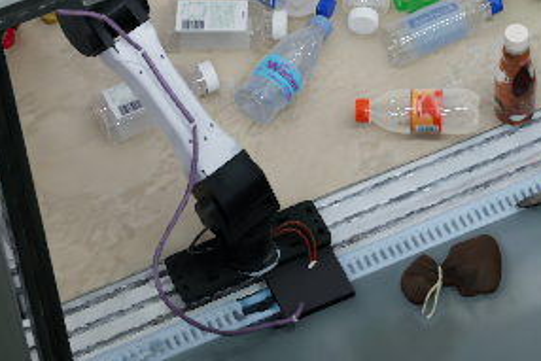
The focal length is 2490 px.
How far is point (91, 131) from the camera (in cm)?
321.6
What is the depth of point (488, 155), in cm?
321.4
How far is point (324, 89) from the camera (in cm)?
327.3
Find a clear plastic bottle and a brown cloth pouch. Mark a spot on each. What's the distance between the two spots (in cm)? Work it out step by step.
Clear plastic bottle: pixel (396, 114), depth ≈ 319.3 cm
Brown cloth pouch: pixel (483, 256), depth ≈ 309.4 cm
Difference across the image ≈ 20.4 cm
Depth difference = 319.3 - 309.4 = 9.9 cm
Total distance = √(difference across the image² + depth difference²) = √(20.4² + 9.9²) = 22.7 cm
